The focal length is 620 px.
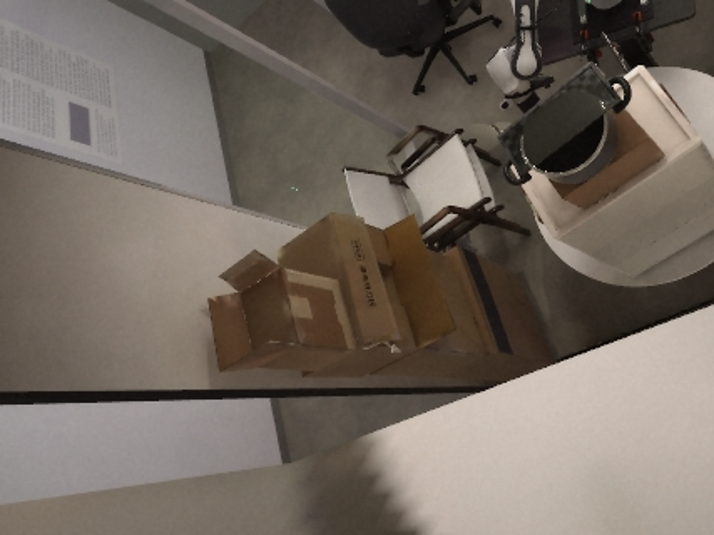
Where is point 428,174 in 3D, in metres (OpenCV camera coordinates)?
(0.397, -0.511, 3.381)

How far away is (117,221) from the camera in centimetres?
201.3

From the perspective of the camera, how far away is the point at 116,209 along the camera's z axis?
2028 millimetres

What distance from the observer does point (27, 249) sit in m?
1.740

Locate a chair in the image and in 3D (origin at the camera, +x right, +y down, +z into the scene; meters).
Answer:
(453, 173), at (0.518, -0.504, 3.271)

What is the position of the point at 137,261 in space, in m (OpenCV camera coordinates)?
(-0.699, -0.019, 2.004)

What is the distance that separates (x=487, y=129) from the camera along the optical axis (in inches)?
150.38

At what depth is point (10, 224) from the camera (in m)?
1.735

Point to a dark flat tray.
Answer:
(581,101)

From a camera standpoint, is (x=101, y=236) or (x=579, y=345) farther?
(x=579, y=345)

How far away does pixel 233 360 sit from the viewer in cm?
195.5

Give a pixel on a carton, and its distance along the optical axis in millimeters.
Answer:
[300,333], 1928 millimeters

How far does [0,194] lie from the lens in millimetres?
1751

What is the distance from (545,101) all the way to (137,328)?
134.6 centimetres

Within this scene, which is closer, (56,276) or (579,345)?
(56,276)

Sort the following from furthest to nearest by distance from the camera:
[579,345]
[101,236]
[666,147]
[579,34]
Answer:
[579,345]
[579,34]
[101,236]
[666,147]

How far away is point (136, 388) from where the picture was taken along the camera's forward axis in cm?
180.6

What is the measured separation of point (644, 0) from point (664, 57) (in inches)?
41.52

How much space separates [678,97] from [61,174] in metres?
2.276

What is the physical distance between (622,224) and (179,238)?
1.477 meters
